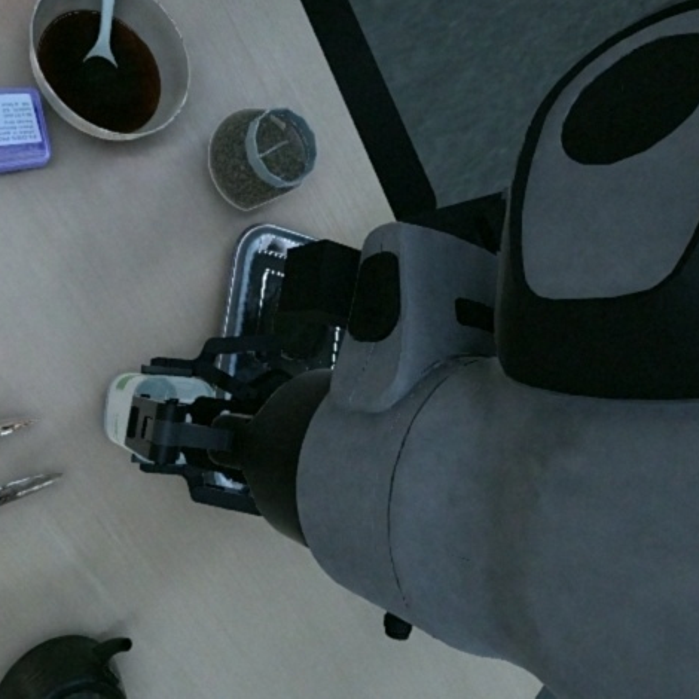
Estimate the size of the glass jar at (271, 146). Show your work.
Real size ≈ 9.1 cm
Edge pixels: (211, 175), (310, 129)
Size in the image = √((310 - 211)² + (175 - 129)²) = 109 px
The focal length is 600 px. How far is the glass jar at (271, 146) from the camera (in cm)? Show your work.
Depth = focal length · real size / size in the image = 600 · 9.1 / 109 = 50.1 cm
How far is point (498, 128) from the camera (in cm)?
184.9
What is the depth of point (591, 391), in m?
0.127
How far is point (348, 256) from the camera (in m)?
0.214
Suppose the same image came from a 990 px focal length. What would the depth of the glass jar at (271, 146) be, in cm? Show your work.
Depth = focal length · real size / size in the image = 990 · 9.1 / 109 = 82.7 cm
